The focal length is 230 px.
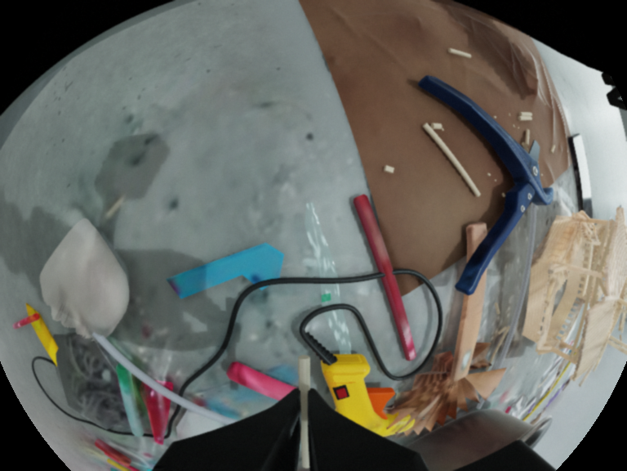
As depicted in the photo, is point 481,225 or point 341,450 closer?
point 341,450

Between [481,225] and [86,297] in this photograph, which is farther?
[481,225]

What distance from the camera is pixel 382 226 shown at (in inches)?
5.82

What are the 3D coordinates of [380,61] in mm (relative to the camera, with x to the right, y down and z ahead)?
(50, -130, 135)

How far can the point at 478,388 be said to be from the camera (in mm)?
165

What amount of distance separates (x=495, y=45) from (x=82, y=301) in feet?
1.54

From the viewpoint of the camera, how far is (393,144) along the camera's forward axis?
143mm

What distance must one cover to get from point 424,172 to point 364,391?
0.542ft

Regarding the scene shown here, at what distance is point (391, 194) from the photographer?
0.15 metres

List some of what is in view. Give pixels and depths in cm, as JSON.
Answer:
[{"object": "clear wrapper", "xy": [313, 226], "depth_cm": 14.2}, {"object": "blue pipe cutter", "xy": [524, 168], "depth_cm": 13.9}, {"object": "brown paper fan", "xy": [427, 394], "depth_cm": 16.6}, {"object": "yellow hot glue gun", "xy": [353, 403], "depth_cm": 14.2}, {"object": "red thin stick", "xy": [371, 231], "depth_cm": 14.2}, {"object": "blue scrap", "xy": [243, 263], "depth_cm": 13.7}]

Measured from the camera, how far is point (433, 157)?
14.9 centimetres

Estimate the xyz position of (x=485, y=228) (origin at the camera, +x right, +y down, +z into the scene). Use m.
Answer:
(0.138, -0.006, 0.152)

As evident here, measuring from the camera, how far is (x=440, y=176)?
152 mm

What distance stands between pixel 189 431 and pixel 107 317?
0.448 ft

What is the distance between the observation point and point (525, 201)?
0.14 m

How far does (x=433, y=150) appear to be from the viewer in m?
0.15

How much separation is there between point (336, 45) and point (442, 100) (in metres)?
0.09

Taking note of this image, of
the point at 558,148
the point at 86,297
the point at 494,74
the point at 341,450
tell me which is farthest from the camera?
the point at 558,148
